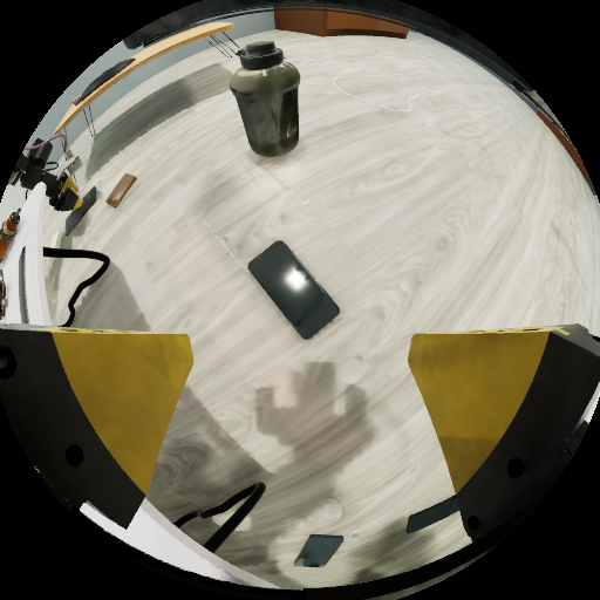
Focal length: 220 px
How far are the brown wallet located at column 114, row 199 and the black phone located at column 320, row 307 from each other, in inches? 22.0 inches
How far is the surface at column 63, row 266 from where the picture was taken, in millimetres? 352 millimetres
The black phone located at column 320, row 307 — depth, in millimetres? 313 millimetres
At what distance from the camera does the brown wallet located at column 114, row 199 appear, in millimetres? 359 millimetres
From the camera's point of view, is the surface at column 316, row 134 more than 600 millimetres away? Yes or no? no
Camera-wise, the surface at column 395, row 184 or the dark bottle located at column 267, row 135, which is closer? the dark bottle located at column 267, row 135
